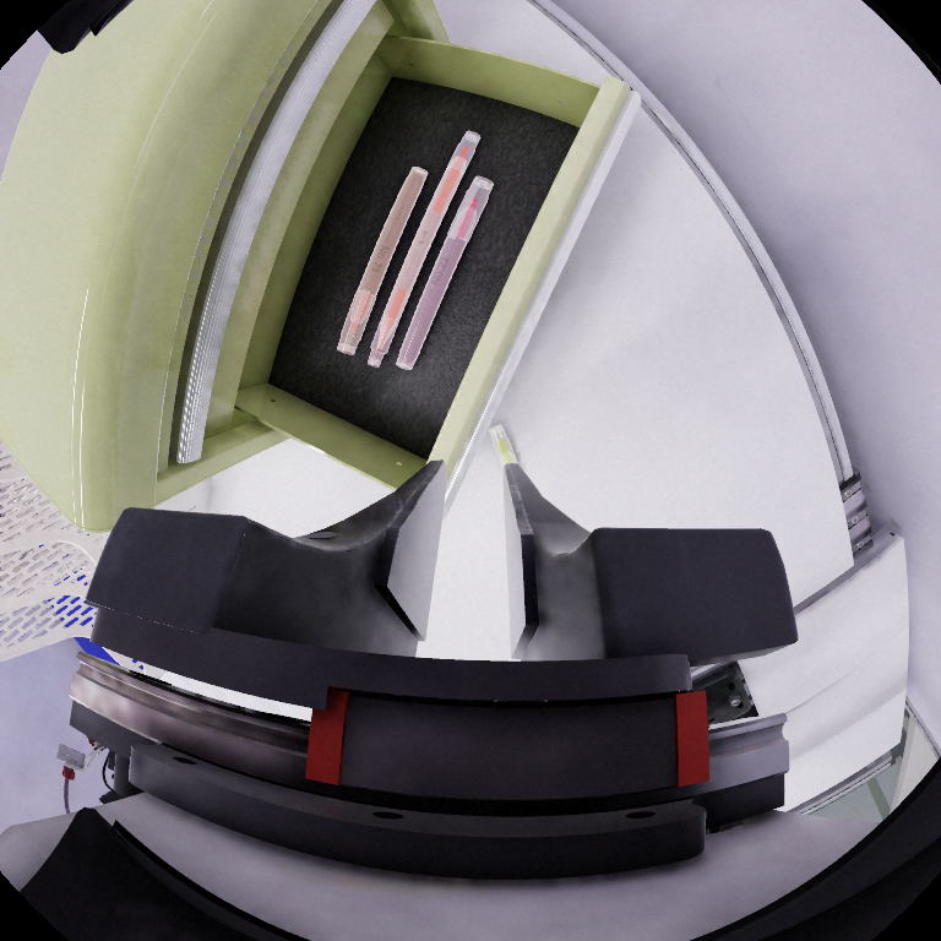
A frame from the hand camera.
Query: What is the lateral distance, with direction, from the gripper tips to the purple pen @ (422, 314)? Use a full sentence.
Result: The side offset from the fingertips to the purple pen @ (422, 314) works out to 3.4 cm to the left.
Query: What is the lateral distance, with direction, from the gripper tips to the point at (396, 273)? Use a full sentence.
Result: The side offset from the fingertips to the point at (396, 273) works out to 5.2 cm to the left.
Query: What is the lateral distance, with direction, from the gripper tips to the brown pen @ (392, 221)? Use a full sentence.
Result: The side offset from the fingertips to the brown pen @ (392, 221) works out to 5.2 cm to the left.
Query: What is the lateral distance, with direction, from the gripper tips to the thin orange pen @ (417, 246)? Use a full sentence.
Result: The side offset from the fingertips to the thin orange pen @ (417, 246) works out to 3.7 cm to the left.
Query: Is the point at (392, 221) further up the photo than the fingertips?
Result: Yes.
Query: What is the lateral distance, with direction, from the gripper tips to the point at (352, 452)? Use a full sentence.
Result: The side offset from the fingertips to the point at (352, 452) works out to 7.0 cm to the left.
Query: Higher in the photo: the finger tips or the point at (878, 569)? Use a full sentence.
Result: The finger tips are higher in the photo.
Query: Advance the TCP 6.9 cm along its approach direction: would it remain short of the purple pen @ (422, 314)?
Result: Yes.
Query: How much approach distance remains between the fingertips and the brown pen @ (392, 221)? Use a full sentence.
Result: To be level with the brown pen @ (392, 221), the gripper must still advance 15.1 cm.
